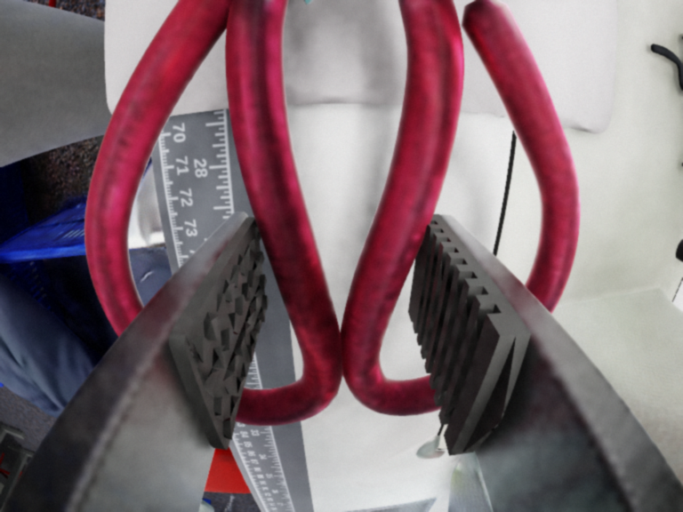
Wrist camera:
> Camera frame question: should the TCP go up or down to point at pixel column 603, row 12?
up
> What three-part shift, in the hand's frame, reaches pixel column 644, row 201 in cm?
right by 14.3; up by 0.8; forward by 4.5
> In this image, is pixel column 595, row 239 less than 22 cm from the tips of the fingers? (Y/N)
Y
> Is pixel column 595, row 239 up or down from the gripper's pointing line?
down
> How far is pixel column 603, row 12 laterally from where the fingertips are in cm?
right by 9.4
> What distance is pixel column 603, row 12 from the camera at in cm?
6.9
